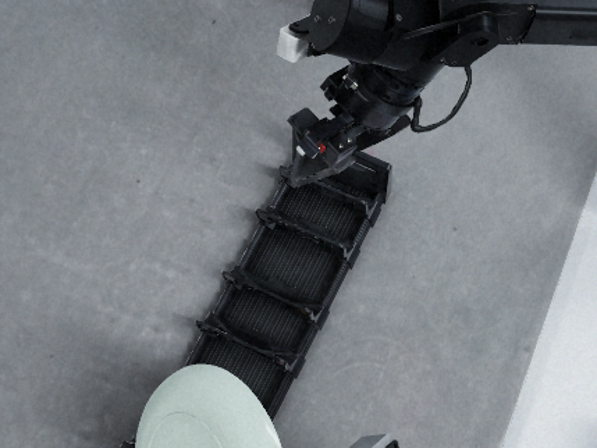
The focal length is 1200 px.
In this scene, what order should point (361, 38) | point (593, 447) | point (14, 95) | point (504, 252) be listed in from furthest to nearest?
point (14, 95), point (504, 252), point (593, 447), point (361, 38)

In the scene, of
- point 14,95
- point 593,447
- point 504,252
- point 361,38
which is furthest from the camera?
point 14,95

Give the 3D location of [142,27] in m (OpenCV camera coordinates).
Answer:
(-0.189, -0.239, 1.468)

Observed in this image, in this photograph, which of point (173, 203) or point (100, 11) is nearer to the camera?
point (173, 203)

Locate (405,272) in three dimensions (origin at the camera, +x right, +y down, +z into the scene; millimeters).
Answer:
(119, 53, 1339)

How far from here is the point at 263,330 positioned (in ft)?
4.327

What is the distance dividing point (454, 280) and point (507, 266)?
0.061 m

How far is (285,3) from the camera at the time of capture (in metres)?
1.469

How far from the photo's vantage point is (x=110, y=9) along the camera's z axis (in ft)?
4.851

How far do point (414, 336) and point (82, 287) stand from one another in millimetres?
374

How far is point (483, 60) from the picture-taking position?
1427 millimetres

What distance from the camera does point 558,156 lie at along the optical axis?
137.8 centimetres

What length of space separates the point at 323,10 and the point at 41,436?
2.015 feet

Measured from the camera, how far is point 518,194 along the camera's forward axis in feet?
4.478

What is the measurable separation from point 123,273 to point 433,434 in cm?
38.9

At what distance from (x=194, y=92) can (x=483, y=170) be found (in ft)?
1.159

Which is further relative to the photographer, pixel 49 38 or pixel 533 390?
pixel 49 38

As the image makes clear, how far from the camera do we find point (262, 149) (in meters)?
1.402

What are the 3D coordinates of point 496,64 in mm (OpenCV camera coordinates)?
(234, -189, 1424)

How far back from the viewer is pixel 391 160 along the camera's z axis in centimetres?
138.8

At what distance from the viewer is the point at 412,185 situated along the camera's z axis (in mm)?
1376

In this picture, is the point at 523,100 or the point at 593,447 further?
the point at 523,100

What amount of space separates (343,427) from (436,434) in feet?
0.325
